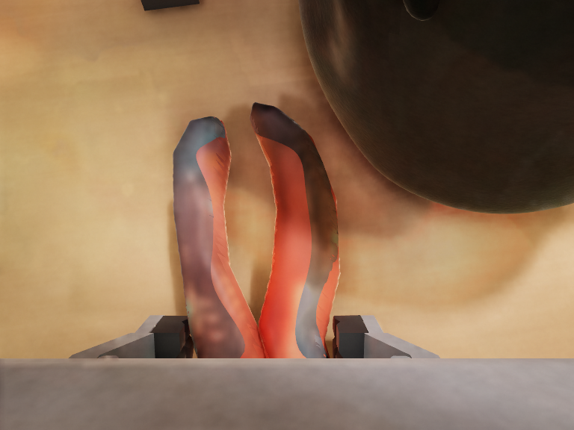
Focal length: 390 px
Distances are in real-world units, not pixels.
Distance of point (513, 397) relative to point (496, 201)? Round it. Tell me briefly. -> Close to 9 cm.
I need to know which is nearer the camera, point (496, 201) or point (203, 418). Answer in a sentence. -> Point (203, 418) is closer.
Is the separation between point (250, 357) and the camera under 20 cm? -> yep
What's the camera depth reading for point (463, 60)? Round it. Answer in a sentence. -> I'd estimate 9 cm.
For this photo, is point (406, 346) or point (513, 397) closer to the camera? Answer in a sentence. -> Point (513, 397) is nearer.
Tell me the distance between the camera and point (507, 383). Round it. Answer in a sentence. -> It's about 8 cm away.
